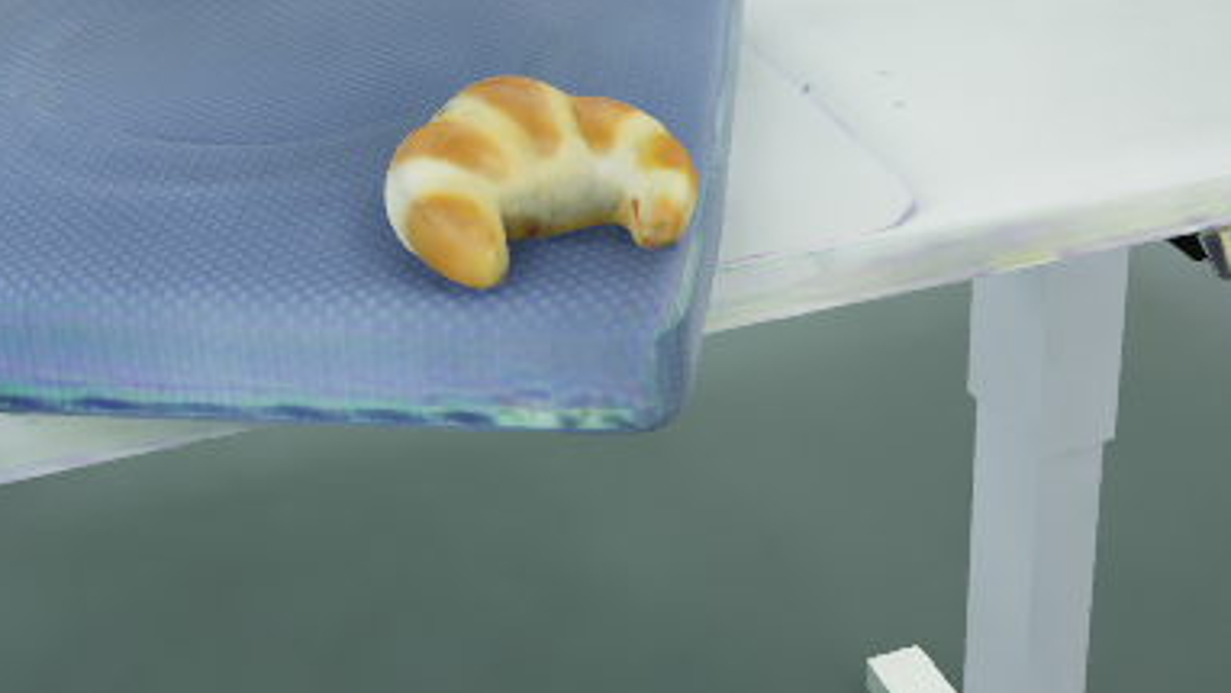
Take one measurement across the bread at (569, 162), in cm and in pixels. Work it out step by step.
True span ≈ 9.8 cm
Opposite edges: (387, 206), (675, 138)
Apparent span = √((675 − 387)² + (206 − 138)²) = 296 px
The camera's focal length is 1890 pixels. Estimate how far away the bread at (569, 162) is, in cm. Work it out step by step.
Depth = focal length × true span ÷ apparent span = 1890 × 9.8 ÷ 296 = 62.6 cm
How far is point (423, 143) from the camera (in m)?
0.602
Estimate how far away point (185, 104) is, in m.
0.710
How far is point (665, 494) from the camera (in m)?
1.920
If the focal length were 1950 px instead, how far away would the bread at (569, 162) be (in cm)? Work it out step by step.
Depth = focal length × true span ÷ apparent span = 1950 × 9.8 ÷ 296 = 64.6 cm
